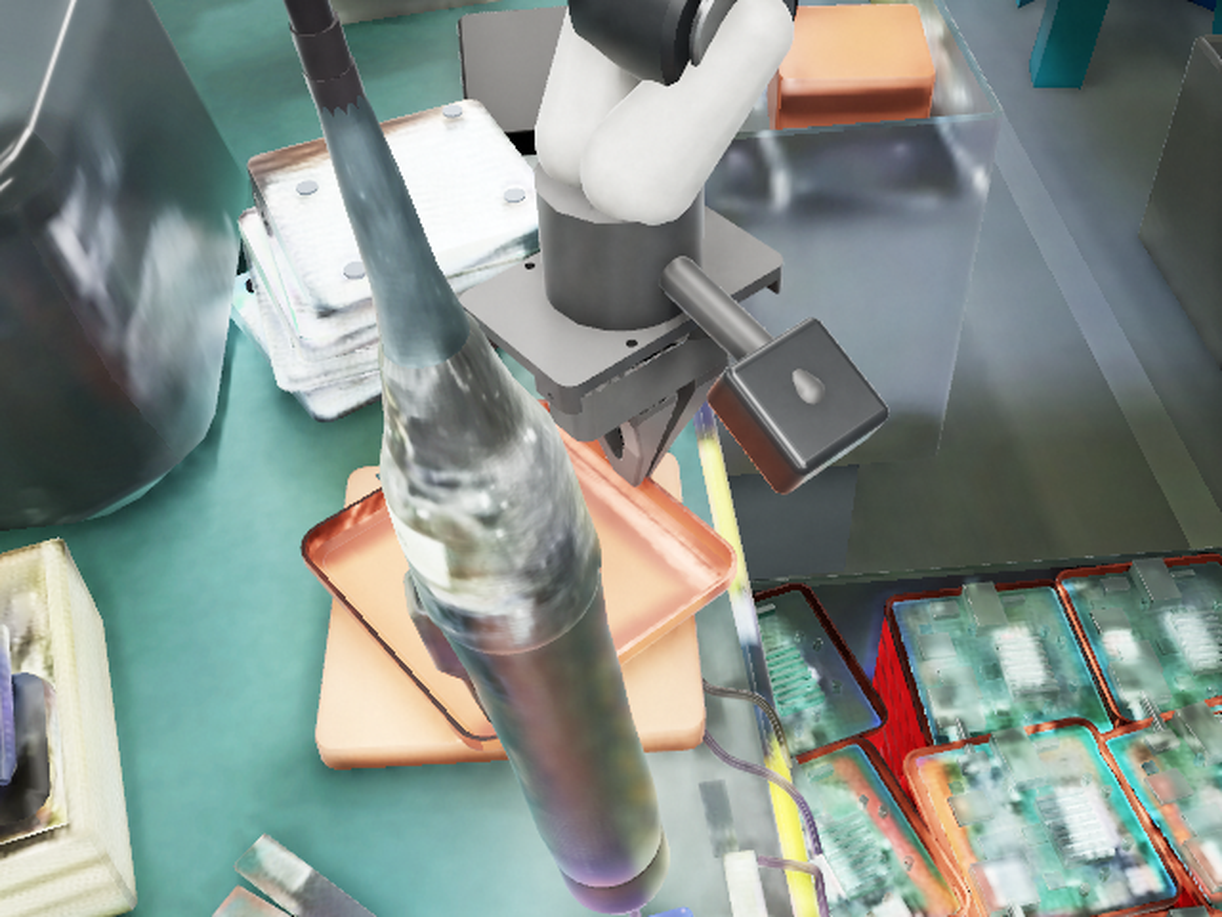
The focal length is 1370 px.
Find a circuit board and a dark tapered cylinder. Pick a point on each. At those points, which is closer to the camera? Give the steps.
Circuit board: pixel (1011, 854), depth ≈ 79.8 cm
Dark tapered cylinder: pixel (560, 732), depth ≈ 31.3 cm
Depths: 31.3 < 79.8
Closer: dark tapered cylinder
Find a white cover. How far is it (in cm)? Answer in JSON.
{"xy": [359, 394], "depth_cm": 63.8}
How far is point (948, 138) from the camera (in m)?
1.080
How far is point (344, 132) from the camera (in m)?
0.192
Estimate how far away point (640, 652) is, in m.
0.523
